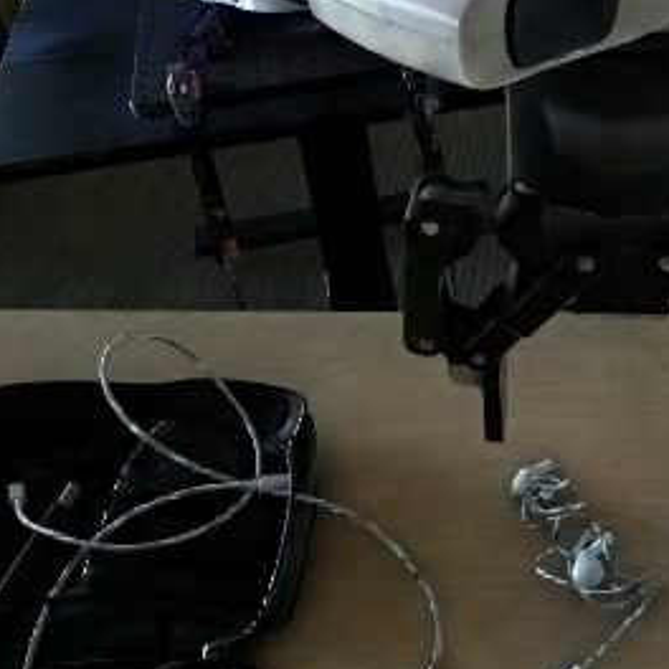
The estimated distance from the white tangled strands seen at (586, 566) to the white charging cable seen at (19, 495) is 30 cm.
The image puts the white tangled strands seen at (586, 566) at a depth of 42 cm.
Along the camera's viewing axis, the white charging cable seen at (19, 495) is 53 cm out.
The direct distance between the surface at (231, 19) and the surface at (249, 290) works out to 100 cm.
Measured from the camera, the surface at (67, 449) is 57 cm away.
